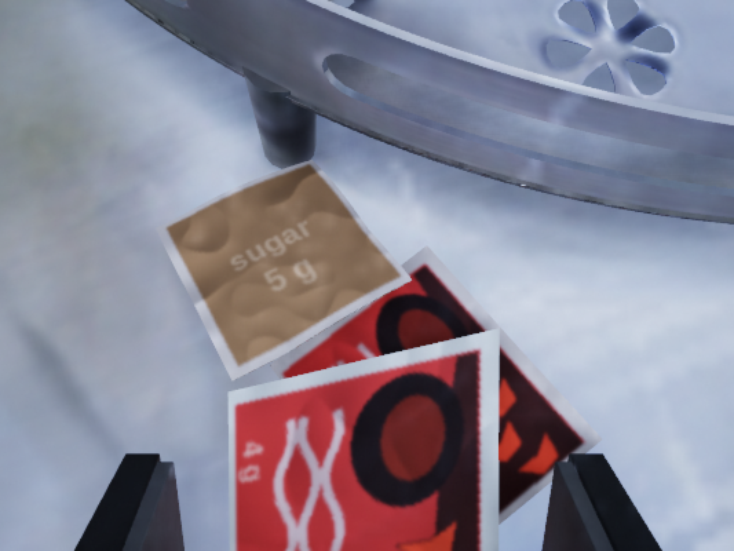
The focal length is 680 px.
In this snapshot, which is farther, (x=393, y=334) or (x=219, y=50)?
(x=393, y=334)

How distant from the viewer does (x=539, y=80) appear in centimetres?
10.7

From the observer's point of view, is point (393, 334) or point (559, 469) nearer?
point (559, 469)

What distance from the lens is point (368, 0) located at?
0.484 feet

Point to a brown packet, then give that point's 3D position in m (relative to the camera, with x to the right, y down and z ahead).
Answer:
[247,281], at (-0.028, 0.001, 0.157)

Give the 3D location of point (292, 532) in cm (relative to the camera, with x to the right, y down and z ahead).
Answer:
(-1.6, 5.4, 14.1)

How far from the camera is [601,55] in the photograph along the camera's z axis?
5.75 inches

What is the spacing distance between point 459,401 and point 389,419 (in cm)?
1.6

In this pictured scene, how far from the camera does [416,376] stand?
5.95 inches

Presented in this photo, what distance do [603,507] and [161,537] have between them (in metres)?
0.08

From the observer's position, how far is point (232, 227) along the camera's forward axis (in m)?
0.16

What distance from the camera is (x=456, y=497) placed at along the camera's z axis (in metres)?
0.14

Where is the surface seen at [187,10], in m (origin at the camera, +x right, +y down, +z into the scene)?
(-0.035, -0.052, 0.132)

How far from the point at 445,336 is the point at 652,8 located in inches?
3.37

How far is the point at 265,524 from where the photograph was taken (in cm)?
14.2

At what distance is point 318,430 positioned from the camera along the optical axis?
0.15 metres

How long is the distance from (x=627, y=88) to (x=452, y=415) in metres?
0.08
